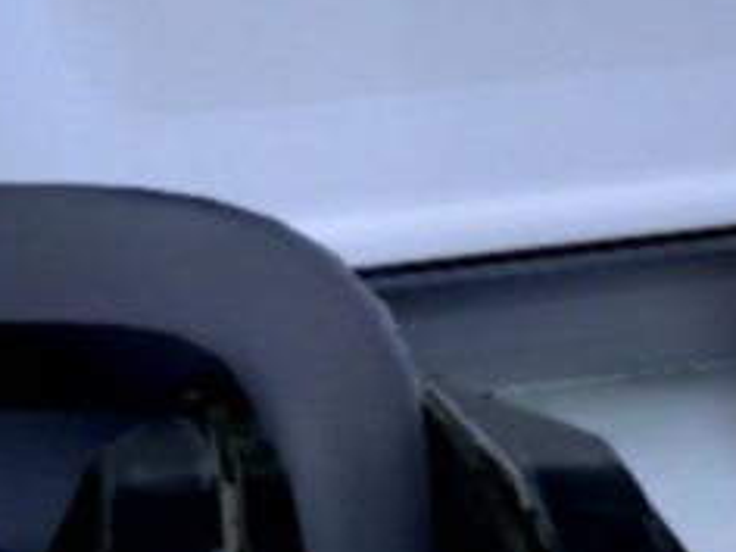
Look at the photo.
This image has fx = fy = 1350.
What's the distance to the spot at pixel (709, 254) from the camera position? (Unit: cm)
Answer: 15.2 cm
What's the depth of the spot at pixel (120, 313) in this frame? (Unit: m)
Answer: 0.102 m
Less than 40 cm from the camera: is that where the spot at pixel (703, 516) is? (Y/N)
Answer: Y
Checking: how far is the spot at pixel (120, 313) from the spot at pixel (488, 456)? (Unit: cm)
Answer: 3.4 cm
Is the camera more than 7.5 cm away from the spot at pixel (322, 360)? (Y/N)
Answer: Y
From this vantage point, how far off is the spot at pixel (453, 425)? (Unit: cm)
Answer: 9.3 cm
